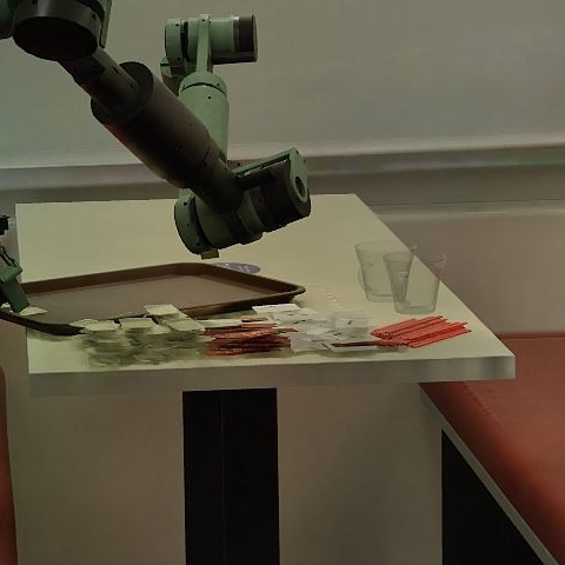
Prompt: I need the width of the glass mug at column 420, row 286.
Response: 7 cm

